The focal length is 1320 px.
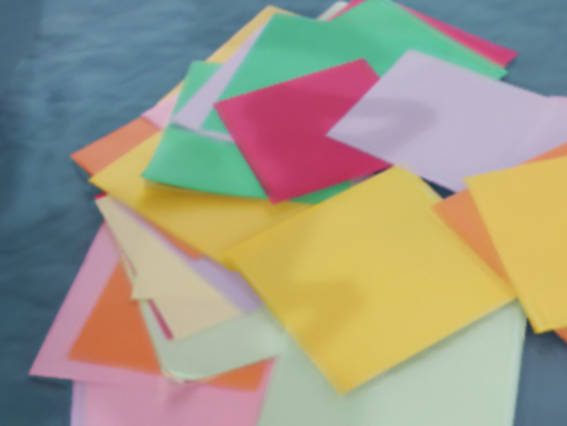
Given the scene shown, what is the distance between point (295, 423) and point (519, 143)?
0.538 ft

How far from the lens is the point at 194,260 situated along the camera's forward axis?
50.7 cm

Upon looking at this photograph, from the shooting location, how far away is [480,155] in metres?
0.535

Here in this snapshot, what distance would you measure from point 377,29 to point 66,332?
21.2 centimetres

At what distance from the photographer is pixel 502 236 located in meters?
0.498

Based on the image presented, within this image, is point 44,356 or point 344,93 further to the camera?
point 344,93

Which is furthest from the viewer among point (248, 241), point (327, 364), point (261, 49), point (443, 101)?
point (261, 49)

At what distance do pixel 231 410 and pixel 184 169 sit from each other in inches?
4.90

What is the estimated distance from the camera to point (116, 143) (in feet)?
1.844

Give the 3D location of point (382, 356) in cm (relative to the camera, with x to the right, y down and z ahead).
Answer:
(3.5, 5.0, 46.2)

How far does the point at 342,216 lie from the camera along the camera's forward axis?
515 mm

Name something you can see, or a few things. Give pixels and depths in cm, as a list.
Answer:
- lilac square (421,115): 55.6 cm
- orange square (456,219): 50.7 cm
- red square (312,164): 53.9 cm

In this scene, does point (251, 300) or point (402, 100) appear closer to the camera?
point (251, 300)

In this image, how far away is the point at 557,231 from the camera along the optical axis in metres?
0.497

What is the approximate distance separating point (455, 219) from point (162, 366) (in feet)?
0.413

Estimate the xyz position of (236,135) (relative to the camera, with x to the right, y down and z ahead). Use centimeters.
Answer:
(-2.0, -3.3, 55.6)

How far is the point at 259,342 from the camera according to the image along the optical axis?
47.5 centimetres

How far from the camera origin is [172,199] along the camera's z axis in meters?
0.533
